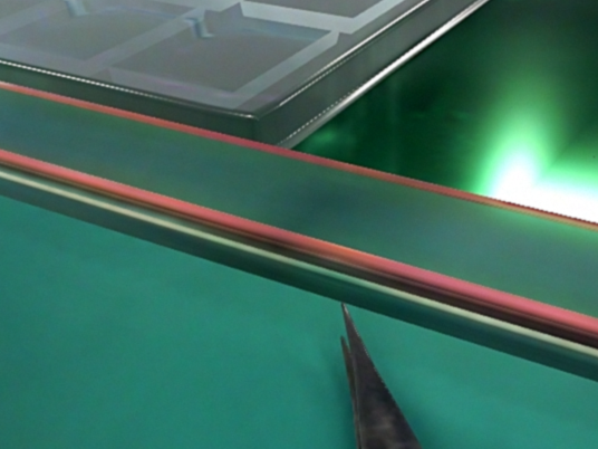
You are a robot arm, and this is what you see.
Prompt: Out of the point at (358, 366) and the point at (252, 222), which is closer in?
Response: the point at (358, 366)

Prompt: how far apart the point at (200, 235) and the point at (415, 314)
Response: approximately 5.0 centimeters

Prompt: Does the camera see the point at (247, 445) from a shorter distance than the point at (460, 335)?
Response: yes

Prompt: What's the range from the camera to the point at (415, 314)?
Response: approximately 17.2 centimeters

Prompt: Estimate the camera's range to the point at (378, 335).
Response: approximately 17.0 centimeters

Prompt: Let me know the depth of the point at (200, 235).
Response: approximately 19.2 centimeters

Prompt: The point at (358, 366) from the point at (460, 335), distance?
Response: approximately 3.1 centimeters

